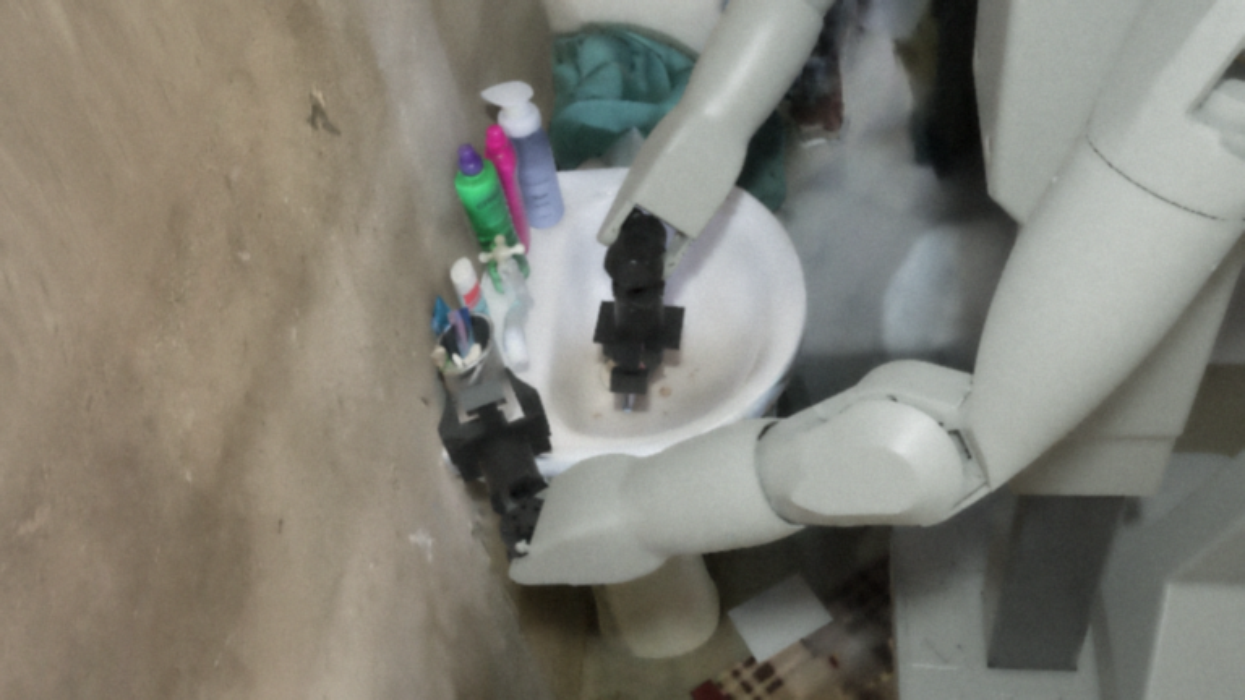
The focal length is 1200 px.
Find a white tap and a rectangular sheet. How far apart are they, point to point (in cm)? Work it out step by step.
White tap: pixel (517, 332), depth ≈ 136.3 cm
Rectangular sheet: pixel (752, 627), depth ≈ 208.5 cm
Offset across the image ≈ 60.8 cm
Depth offset = 208.5 - 136.3 = 72.2 cm
Total distance = √(offset across the image² + depth offset²) = √(60.8² + 72.2²) = 94.4 cm
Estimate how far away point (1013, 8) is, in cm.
85.2
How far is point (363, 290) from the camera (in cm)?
116.0
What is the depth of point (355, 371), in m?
1.140
